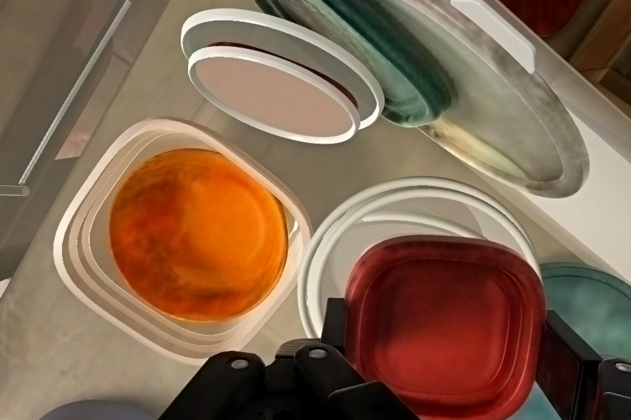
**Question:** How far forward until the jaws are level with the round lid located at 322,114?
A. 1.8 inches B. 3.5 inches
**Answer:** A. 1.8 inches

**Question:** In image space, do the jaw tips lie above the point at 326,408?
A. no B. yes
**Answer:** B. yes

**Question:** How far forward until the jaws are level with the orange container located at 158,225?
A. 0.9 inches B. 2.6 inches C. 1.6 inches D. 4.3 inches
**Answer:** B. 2.6 inches

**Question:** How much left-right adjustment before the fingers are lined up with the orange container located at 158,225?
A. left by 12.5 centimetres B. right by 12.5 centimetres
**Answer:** A. left by 12.5 centimetres

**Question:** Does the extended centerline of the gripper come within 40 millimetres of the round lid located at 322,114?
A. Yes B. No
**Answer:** B. No

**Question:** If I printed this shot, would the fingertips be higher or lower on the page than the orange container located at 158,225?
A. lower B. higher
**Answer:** A. lower

